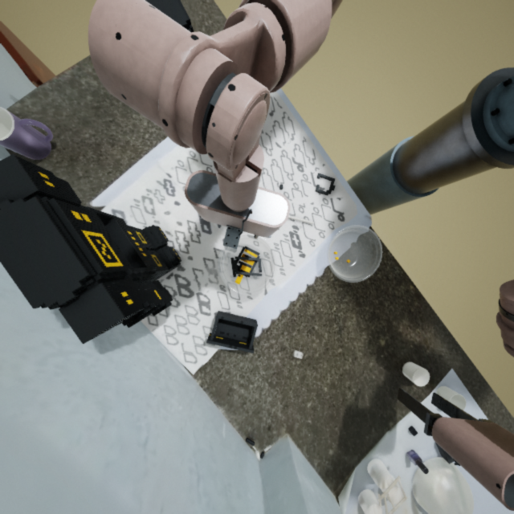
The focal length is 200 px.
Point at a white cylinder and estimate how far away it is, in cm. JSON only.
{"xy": [411, 371], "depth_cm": 56.0}
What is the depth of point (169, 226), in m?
0.537
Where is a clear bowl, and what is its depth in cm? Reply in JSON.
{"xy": [361, 250], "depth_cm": 57.7}
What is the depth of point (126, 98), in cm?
13.3
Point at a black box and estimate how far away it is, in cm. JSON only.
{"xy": [227, 332], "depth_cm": 54.1}
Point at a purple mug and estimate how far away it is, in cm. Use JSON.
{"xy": [25, 144], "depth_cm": 45.8}
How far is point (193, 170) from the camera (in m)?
0.544
